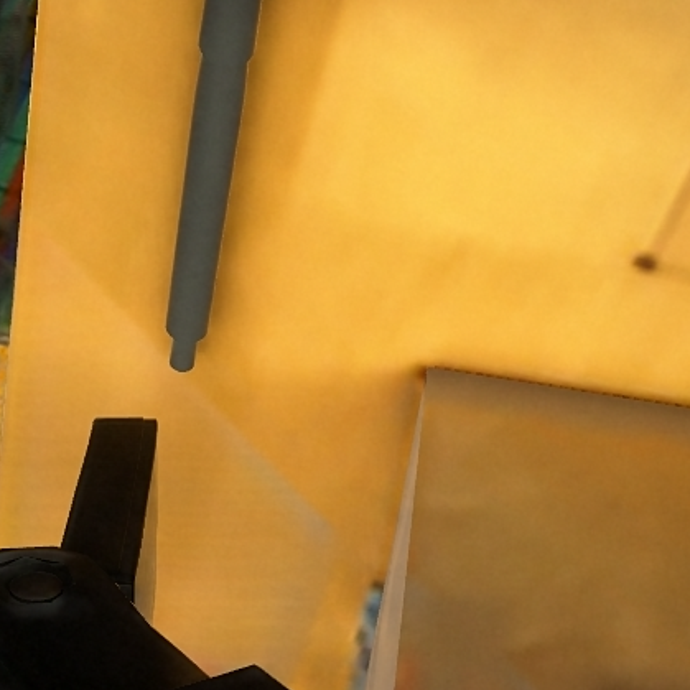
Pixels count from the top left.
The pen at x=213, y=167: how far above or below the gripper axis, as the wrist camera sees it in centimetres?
0.9 centimeters up
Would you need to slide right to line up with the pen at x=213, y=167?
no
